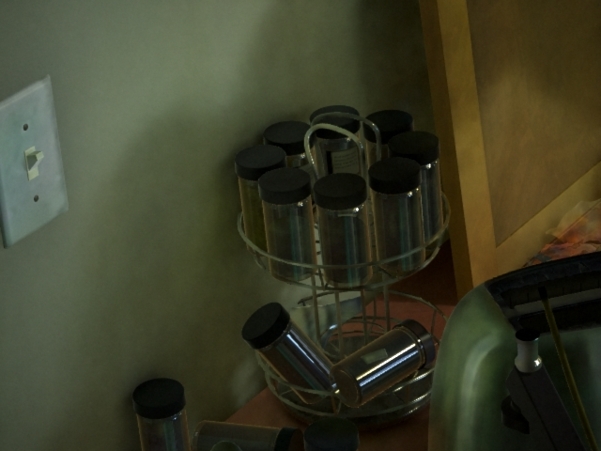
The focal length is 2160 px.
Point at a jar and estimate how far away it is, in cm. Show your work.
Pixel: (159, 423)
Edges: (137, 417), (185, 413)
Size in pixels = sqrt((185 - 137)**2 + (417 - 413)**2) = 48 px
Real size ~ 4.0 cm
Depth = focal length * real size / size in pixels = 2160 * 4.0 / 48 = 180.0 cm
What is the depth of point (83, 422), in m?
1.753
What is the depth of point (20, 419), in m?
1.688
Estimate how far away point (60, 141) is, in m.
1.648
